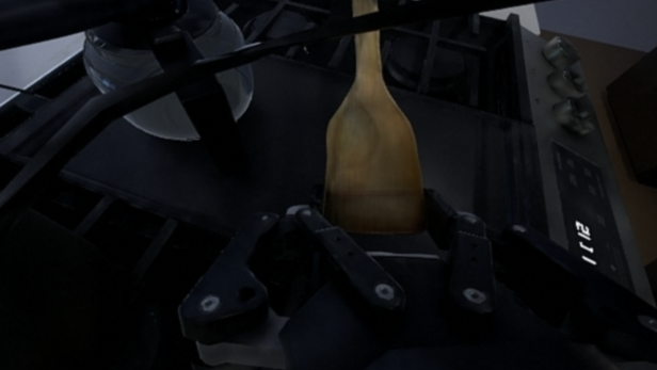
> What's the distance from my viewpoint to the wooden spatula at (x=385, y=139)?
6.6 inches
> Tell me the distance between the range knob at (x=569, y=57) and the wooden spatula at (x=385, y=139).
16.7 inches
> In this picture, how far from the camera is the surface at (x=25, y=330)?
3.7 inches
> Find the distance between the range knob at (x=569, y=57) and the camera.
15.1 inches
> Where along the depth axis is the surface at (x=423, y=113), counting from the camera?
11.3 inches
> Does the surface at (x=324, y=49) lie farther from the camera than the surface at (x=67, y=191)? Return a boolean.
true
> Where along the depth axis is the surface at (x=391, y=334), counting from the camera?
2.6 inches
> I need to know: is the surface at (x=251, y=337) over 1 inch from the camera? Return a boolean.
true
